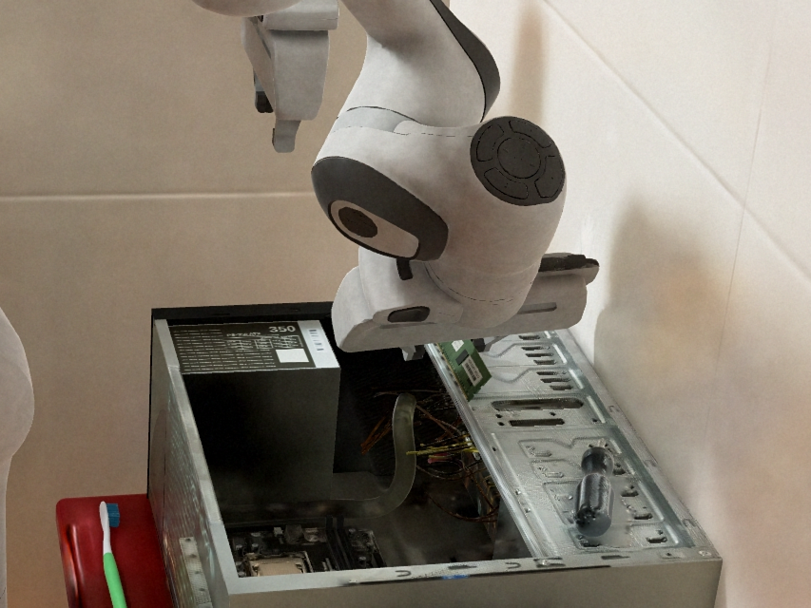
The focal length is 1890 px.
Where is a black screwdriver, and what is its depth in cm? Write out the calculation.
Pixel: (592, 510)
Endpoints: (576, 485), (613, 489)
Size in the image = sqrt((613 - 576)**2 + (489 - 485)**2) = 37 px
Actual size ~ 2.7 cm
Depth = focal length * actual size / size in the image = 1890 * 2.7 / 37 = 137.9 cm
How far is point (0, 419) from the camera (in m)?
1.11
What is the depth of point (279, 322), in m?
1.62
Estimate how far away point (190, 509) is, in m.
1.42
